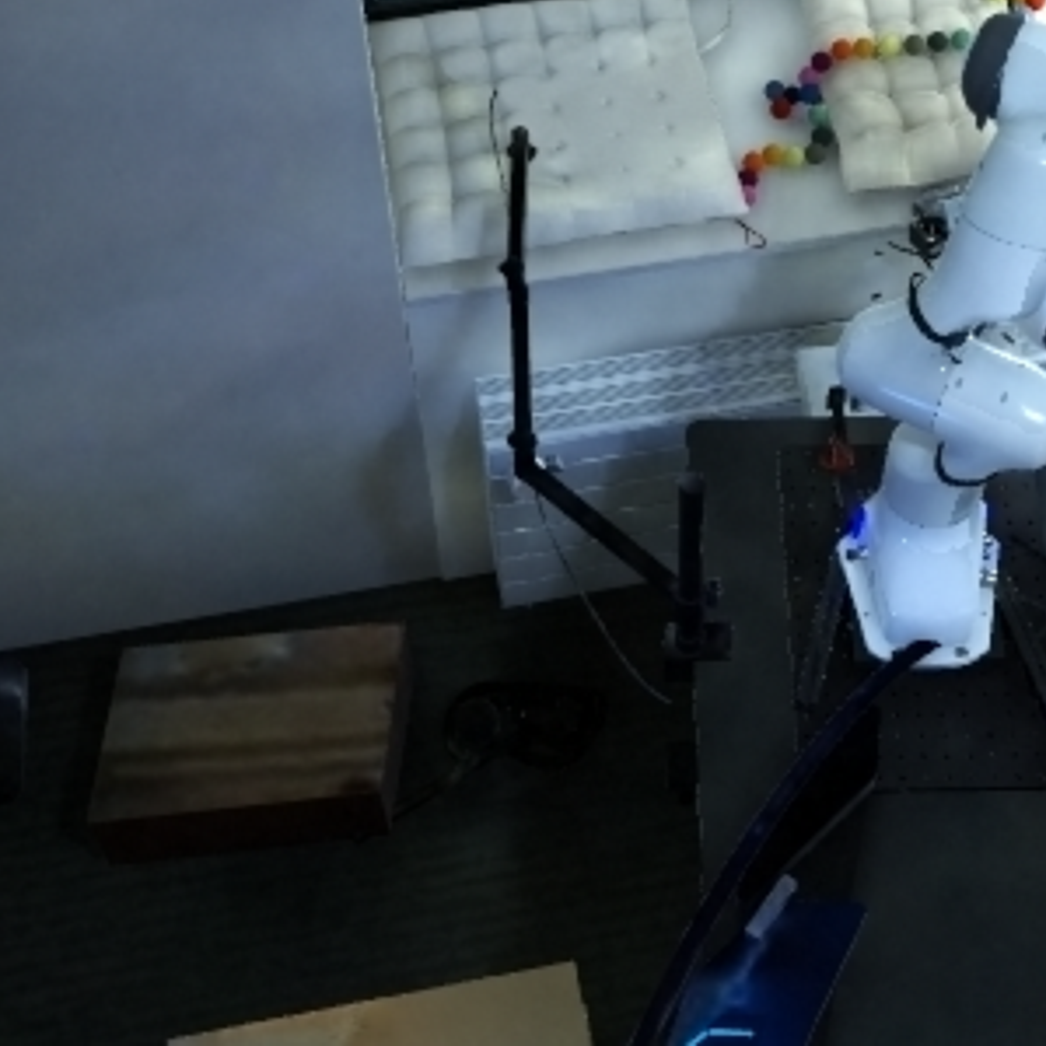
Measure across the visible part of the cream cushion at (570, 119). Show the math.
True size ~ 42.9 cm
Opposite edges: (388, 145), (712, 100)
Size in the image = sqrt((712 - 388)**2 + (145 - 100)**2) = 327 px
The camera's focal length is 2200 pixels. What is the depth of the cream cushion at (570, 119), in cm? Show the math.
Depth = focal length * true size / size in the image = 2200 * 42.9 / 327 = 288.6 cm
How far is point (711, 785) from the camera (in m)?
2.421
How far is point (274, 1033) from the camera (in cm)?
226.5
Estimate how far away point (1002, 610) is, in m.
2.503
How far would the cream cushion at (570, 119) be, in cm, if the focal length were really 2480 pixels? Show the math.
Depth = focal length * true size / size in the image = 2480 * 42.9 / 327 = 325.4 cm
